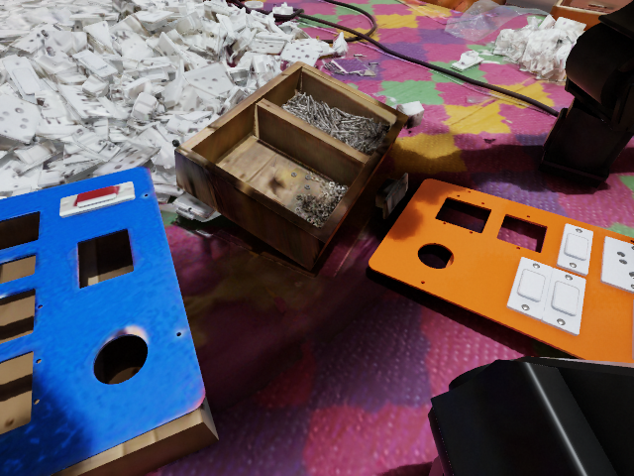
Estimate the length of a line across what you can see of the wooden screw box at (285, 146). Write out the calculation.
Real size ≈ 15.3 cm
Opposite edges: (228, 110), (360, 194)
Apparent size = sqrt((360 - 228)^2 + (194 - 110)^2) = 156 px
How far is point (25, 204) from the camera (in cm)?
30.2
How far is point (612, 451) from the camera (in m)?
0.081
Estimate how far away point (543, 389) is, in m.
0.085
